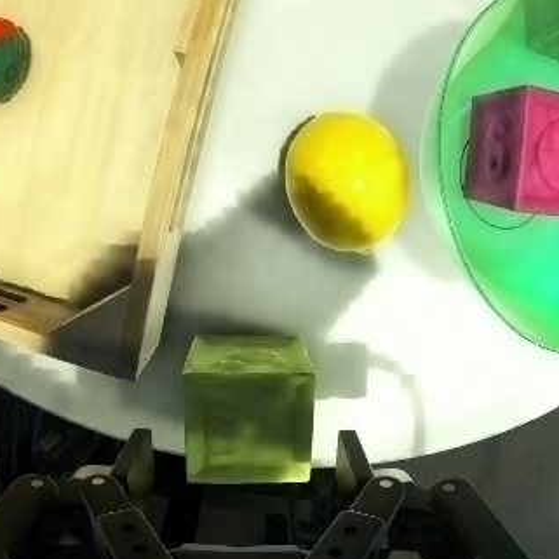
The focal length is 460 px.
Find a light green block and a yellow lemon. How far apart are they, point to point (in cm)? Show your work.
Light green block: at (255, 424), depth ≈ 17.5 cm
Yellow lemon: at (345, 180), depth ≈ 17.2 cm
Difference across the image ≈ 10.5 cm
Depth difference = 17.5 - 17.2 = 0.3 cm
Straight-line distance = √(difference across the image² + depth difference²) = √(10.5² + 0.3²) = 10.5 cm
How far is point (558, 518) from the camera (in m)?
1.002
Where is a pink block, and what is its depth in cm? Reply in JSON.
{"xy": [538, 154], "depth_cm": 16.9}
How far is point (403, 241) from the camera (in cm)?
22.6
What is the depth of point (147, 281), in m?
0.172
